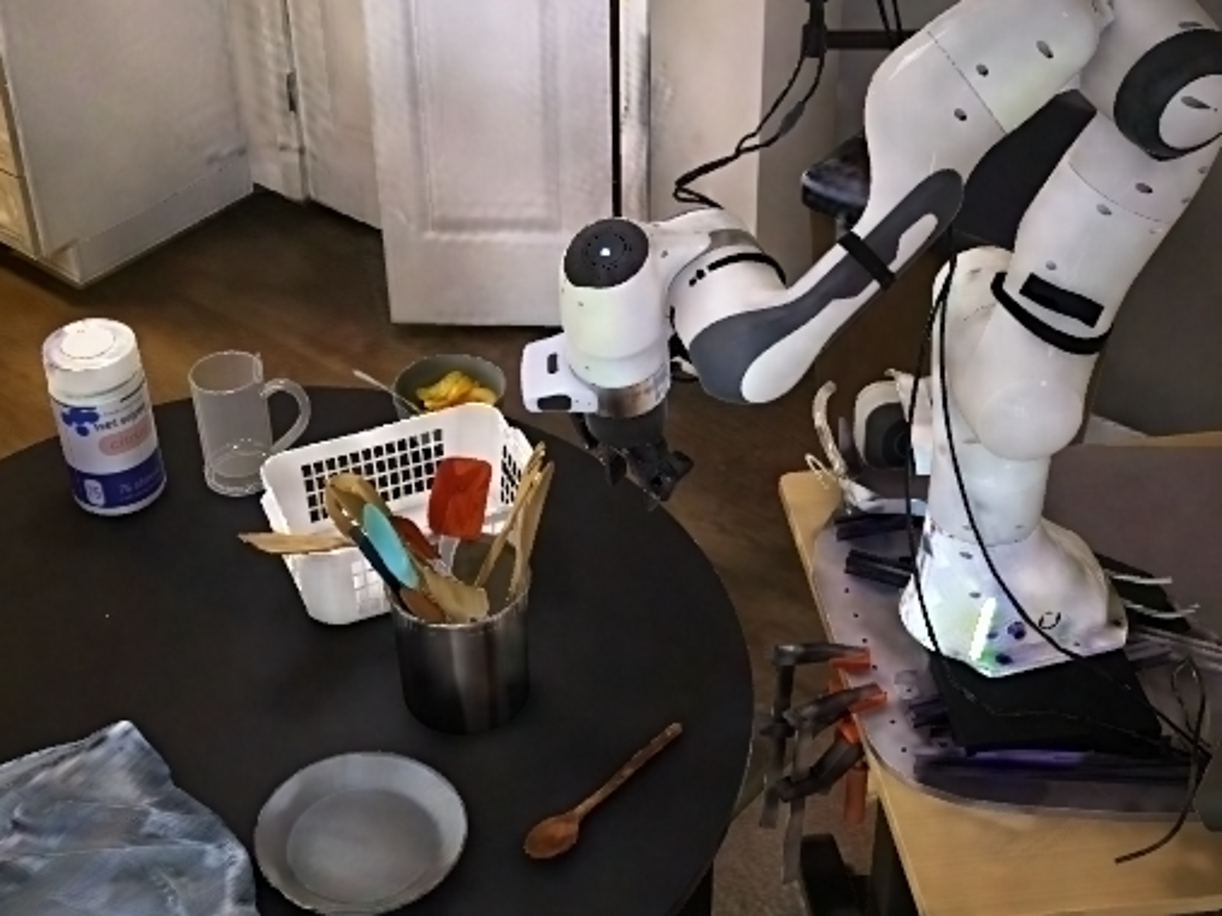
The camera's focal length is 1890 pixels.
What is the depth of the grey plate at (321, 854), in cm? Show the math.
Actual size ≈ 20.3 cm
Edges: (253, 834), (467, 834)
Size in the image = 467 - 253 = 214 px
Distance = focal length × actual size / size in the image = 1890 × 20.3 / 214 = 179.3 cm
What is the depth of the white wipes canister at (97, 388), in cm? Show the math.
Actual size ≈ 23.1 cm
Edges: (83, 320), (123, 513)
Size in the image = √((123 - 83)² + (513 - 320)²) = 197 px
Distance = focal length × actual size / size in the image = 1890 × 23.1 / 197 = 221.6 cm
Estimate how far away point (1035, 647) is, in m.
1.904
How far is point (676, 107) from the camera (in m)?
3.367
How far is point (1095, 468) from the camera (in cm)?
219.0
